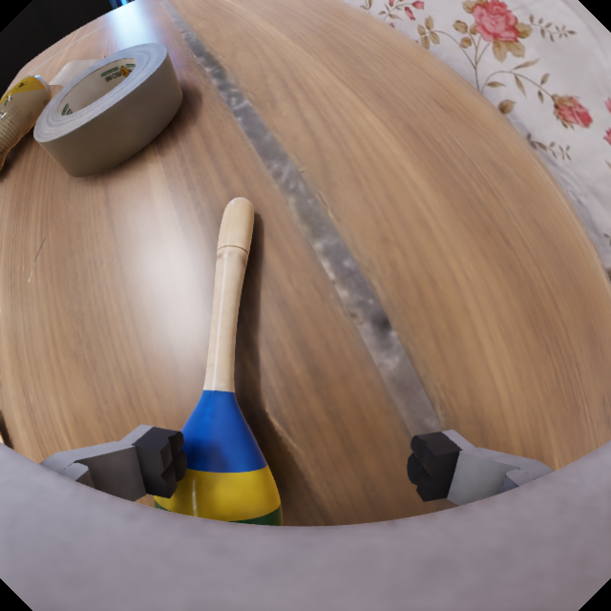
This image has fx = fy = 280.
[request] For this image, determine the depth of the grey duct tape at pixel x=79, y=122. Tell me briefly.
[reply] Estimated at 4.7 inches.
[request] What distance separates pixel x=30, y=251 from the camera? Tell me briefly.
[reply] 5.9 inches from the camera.
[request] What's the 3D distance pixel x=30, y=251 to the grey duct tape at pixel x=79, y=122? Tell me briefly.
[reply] Somewhere around 4.4 inches.
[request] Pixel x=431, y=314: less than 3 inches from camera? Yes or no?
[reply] No
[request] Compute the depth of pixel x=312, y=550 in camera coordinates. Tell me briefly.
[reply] About 1.1 inches from the camera.
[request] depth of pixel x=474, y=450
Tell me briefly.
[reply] Depth: 2.5 inches.
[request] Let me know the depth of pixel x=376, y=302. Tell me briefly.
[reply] Around 5.8 inches.
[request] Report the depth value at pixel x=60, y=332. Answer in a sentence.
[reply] I'd estimate 5.4 inches.
